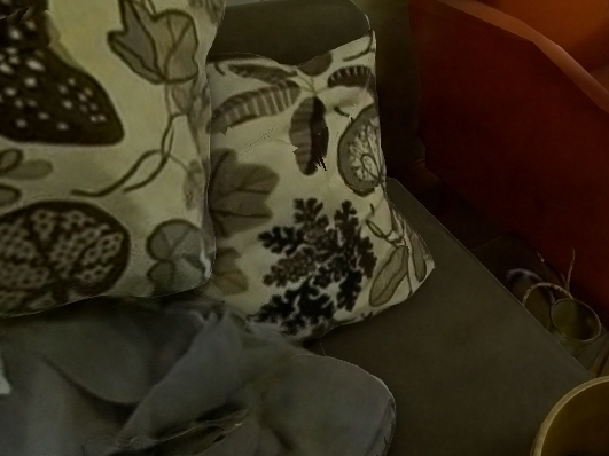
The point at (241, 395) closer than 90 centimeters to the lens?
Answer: yes
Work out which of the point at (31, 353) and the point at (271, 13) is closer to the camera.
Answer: the point at (31, 353)
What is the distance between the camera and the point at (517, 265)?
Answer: around 95.8 centimeters
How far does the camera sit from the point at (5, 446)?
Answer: around 46.5 centimeters
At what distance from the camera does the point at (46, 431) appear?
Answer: around 48.1 centimeters
